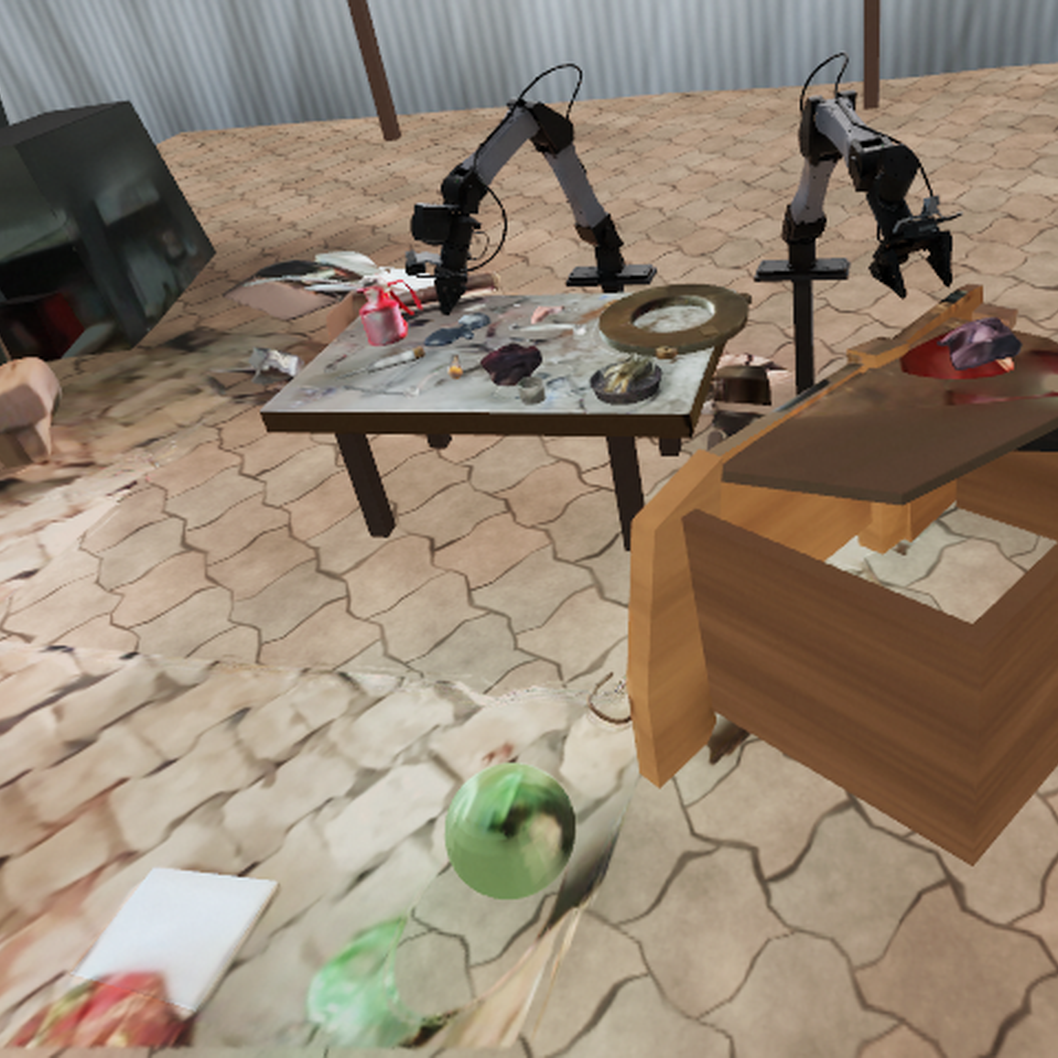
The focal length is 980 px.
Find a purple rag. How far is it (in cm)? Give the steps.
Pixel: (966, 353)
Edge pixels: (950, 350), (1013, 333)
Span in pixels = √((1013 - 950)² + (350 - 333)²) = 65 px
Physical span ≈ 11.3 cm
Depth = focal length · physical span / span in pixels = 980 · 11.3 / 65 = 170.4 cm
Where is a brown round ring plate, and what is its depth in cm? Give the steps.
Pixel: (620, 316)
Edge pixels: (597, 321), (746, 321)
Span in pixels = 746 - 597 = 149 px
Physical span ≈ 32.3 cm
Depth = focal length · physical span / span in pixels = 980 · 32.3 / 149 = 212.4 cm
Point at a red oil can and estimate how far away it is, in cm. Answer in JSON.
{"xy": [375, 314], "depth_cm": 216.9}
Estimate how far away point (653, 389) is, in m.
1.841
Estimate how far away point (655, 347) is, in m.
1.976
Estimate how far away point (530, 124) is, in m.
2.031
